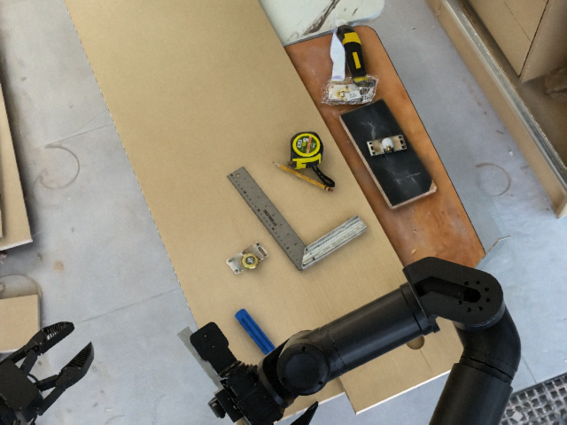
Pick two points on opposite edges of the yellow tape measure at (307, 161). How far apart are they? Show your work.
Real span ≈ 6.5 cm
Opposite edges: (291, 167), (322, 157)
Span in pixels = √((322 - 291)² + (167 - 157)²) = 33 px
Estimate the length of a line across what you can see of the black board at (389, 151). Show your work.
Real span ≈ 10.6 cm
Opposite edges: (365, 165), (409, 140)
Span in pixels = √((409 - 365)² + (165 - 140)²) = 51 px
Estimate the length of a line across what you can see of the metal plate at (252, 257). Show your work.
Real span ≈ 7.5 cm
Opposite edges: (231, 269), (264, 249)
Span in pixels = √((264 - 231)² + (269 - 249)²) = 39 px
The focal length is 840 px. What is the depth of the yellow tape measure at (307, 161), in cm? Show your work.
Depth = focal length · real span / span in pixels = 840 · 6.5 / 33 = 165.5 cm
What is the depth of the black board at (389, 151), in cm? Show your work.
Depth = focal length · real span / span in pixels = 840 · 10.6 / 51 = 174.6 cm
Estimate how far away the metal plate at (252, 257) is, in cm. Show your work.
Depth = focal length · real span / span in pixels = 840 · 7.5 / 39 = 161.5 cm
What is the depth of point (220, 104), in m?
1.789
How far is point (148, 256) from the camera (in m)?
2.511
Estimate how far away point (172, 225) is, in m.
1.658
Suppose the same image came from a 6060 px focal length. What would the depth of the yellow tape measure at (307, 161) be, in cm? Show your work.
Depth = focal length · real span / span in pixels = 6060 · 6.5 / 33 = 1193.6 cm
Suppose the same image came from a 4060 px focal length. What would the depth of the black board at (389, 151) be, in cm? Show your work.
Depth = focal length · real span / span in pixels = 4060 · 10.6 / 51 = 843.8 cm
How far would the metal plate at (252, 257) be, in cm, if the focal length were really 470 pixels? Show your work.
Depth = focal length · real span / span in pixels = 470 · 7.5 / 39 = 90.4 cm
